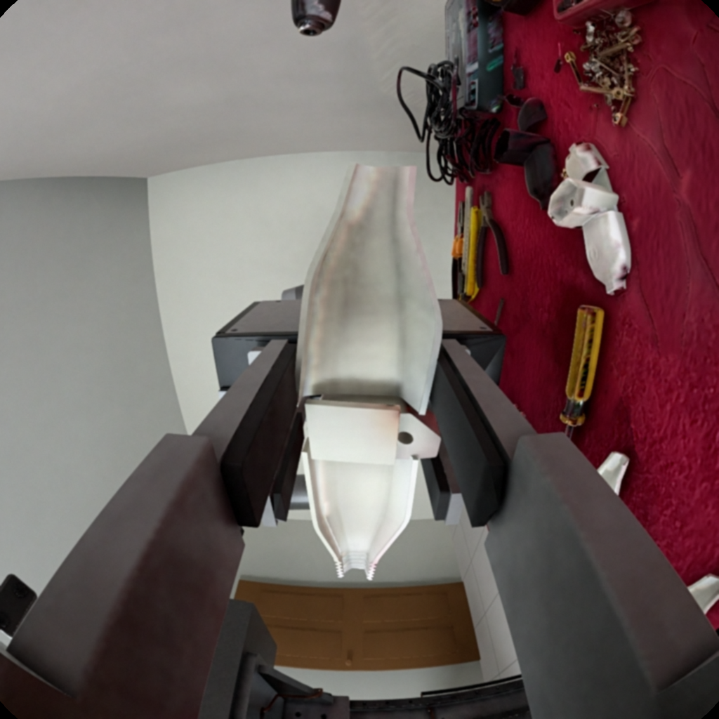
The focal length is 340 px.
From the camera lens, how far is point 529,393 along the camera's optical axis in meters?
0.275

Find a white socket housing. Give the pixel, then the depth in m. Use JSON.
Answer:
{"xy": [601, 241], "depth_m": 0.148}

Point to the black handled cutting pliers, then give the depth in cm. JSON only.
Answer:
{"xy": [503, 260], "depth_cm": 30.8}

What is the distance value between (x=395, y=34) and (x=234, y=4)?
0.359 meters

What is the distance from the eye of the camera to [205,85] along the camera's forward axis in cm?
71.4

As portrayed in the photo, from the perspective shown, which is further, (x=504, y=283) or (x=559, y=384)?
(x=504, y=283)

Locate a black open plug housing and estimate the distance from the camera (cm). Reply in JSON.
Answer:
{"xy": [526, 144], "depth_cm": 20.4}

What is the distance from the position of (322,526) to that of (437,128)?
0.375m

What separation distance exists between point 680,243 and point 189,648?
20.2cm

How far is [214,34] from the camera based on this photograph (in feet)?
1.461

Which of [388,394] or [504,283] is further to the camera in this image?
[504,283]

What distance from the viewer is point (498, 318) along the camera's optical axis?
34.2 cm

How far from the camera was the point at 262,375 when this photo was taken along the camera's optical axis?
0.062 meters

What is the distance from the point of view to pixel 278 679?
295 millimetres

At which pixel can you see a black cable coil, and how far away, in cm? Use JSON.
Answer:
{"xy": [481, 138], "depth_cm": 28.8}

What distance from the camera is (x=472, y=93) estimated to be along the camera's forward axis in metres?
0.253

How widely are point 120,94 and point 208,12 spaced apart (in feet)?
1.582

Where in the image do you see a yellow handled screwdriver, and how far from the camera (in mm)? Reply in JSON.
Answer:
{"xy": [586, 352], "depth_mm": 173}

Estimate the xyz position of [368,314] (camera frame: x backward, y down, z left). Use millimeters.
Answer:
(-78, -10, -2)

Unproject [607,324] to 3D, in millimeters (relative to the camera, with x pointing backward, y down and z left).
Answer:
(-168, -21, -149)

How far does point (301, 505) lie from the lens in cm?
54.9

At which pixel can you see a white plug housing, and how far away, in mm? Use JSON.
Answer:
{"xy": [370, 447], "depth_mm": 81}

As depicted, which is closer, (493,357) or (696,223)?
(696,223)
